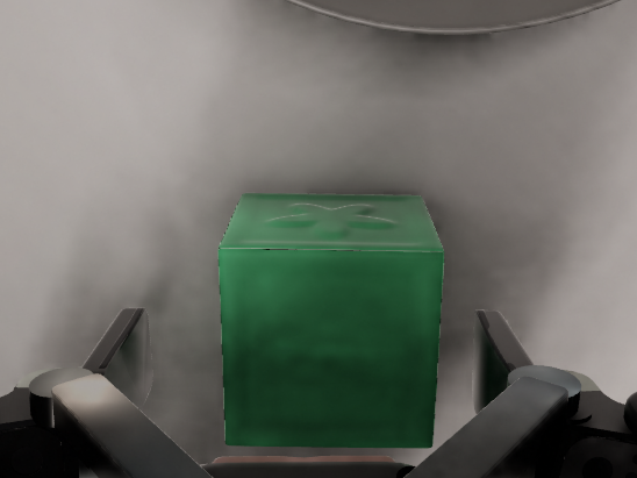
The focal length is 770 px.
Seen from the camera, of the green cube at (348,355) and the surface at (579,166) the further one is the surface at (579,166).
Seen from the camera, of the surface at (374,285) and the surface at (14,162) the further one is the surface at (14,162).
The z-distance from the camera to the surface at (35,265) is 24.4 cm.
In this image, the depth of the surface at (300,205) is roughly 21.9 cm.
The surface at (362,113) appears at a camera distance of 22.7 cm.
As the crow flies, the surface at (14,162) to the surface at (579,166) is 16.9 cm.
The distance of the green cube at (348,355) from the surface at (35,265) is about 11.2 cm.
